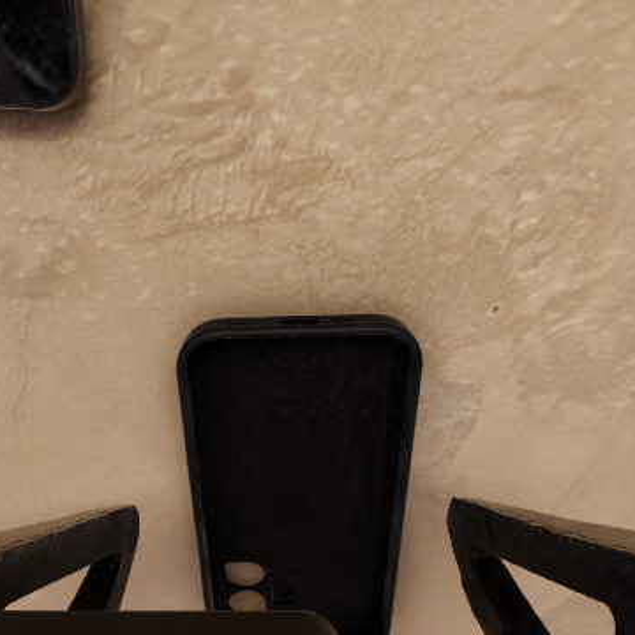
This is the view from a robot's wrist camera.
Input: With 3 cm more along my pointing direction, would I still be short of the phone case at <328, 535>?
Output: Yep.
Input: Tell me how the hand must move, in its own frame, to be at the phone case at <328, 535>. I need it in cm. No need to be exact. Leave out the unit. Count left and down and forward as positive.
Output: [-2, 3, 5]
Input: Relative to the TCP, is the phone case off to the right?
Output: Yep.
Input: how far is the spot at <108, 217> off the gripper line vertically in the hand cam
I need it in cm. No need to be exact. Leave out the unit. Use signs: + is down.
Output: -9
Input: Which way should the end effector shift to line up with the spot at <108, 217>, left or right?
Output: left
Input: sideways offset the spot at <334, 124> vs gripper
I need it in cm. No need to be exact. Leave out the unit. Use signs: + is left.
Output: -1
